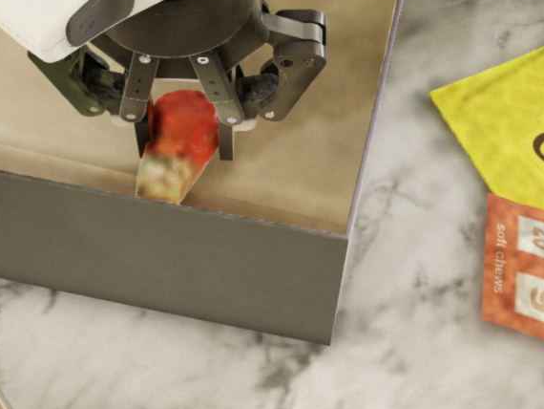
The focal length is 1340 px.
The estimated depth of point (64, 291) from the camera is 68.1 cm.
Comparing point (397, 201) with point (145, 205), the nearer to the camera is point (145, 205).
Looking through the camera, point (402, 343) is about 67.5 cm away.
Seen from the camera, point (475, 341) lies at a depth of 67.7 cm.
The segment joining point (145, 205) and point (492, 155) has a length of 22.6 cm.
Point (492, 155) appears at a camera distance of 72.5 cm.
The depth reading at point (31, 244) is 64.1 cm.
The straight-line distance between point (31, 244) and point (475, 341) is 22.5 cm.
